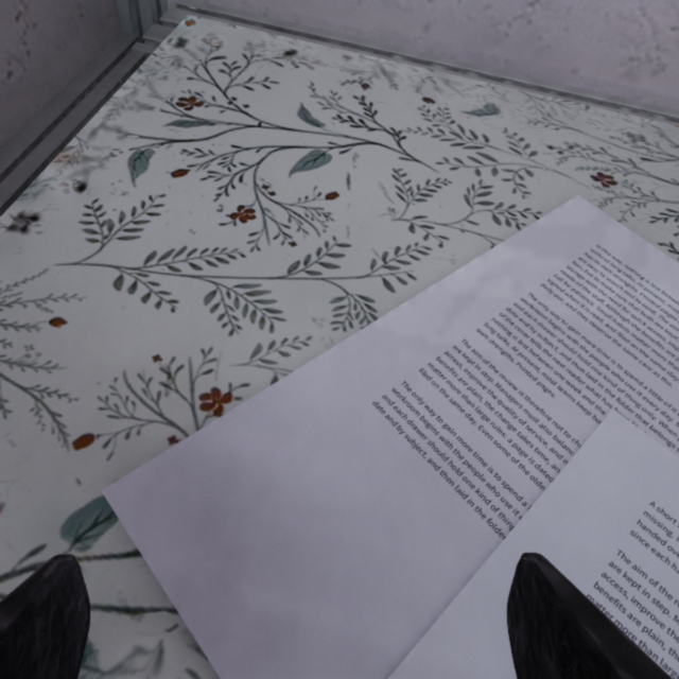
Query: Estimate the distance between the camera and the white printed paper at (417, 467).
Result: 0.230 m
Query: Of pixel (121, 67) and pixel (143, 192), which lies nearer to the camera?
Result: pixel (143, 192)
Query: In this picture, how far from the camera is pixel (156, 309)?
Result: 0.266 m
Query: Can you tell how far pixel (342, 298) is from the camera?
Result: 0.281 m
